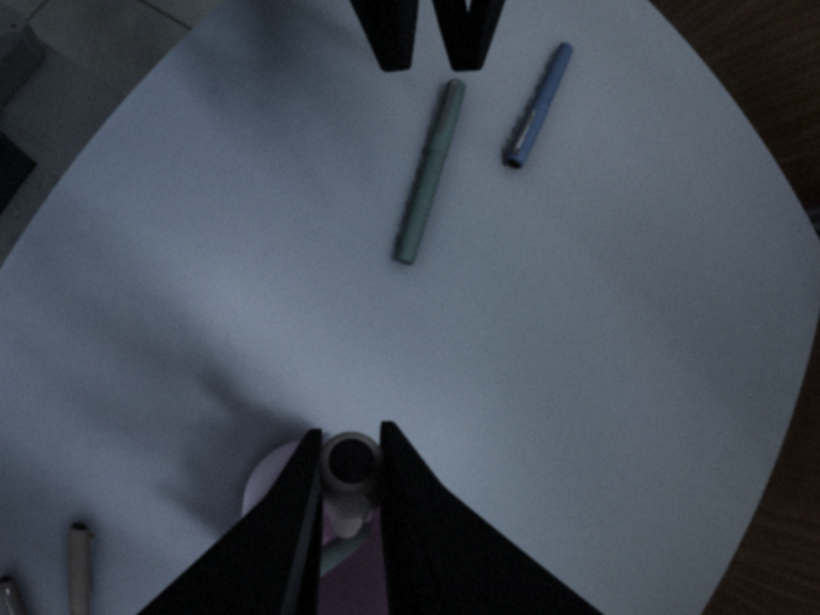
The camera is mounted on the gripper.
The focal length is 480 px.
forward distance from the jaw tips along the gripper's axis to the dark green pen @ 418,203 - 0.204 meters
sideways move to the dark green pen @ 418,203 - right by 0.044 meters
